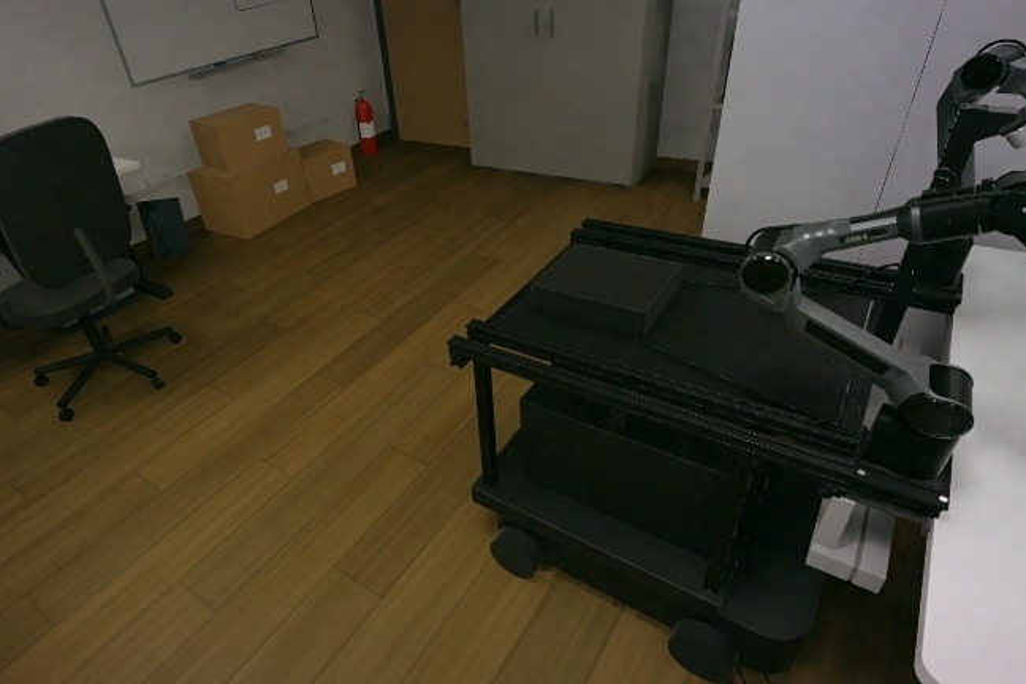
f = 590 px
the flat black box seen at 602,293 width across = 29 cm.
